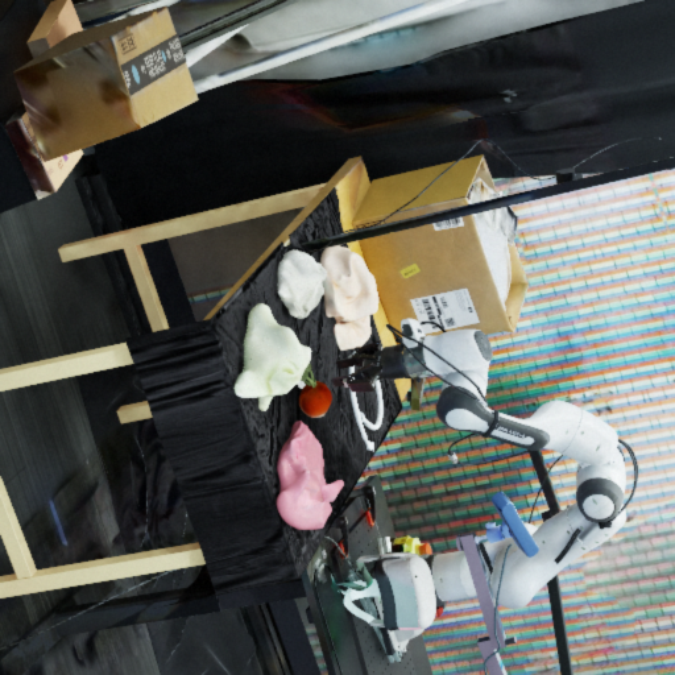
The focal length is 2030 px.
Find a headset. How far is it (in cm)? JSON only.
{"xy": [417, 603], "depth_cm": 456.5}
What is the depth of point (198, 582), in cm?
454.7
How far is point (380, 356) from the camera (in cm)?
446.4
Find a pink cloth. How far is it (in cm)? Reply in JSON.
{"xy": [299, 491], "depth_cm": 432.3}
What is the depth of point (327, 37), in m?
5.219
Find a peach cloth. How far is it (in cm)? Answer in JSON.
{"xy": [353, 288], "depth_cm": 482.1}
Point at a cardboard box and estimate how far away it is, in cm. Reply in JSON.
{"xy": [137, 88], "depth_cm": 424.8}
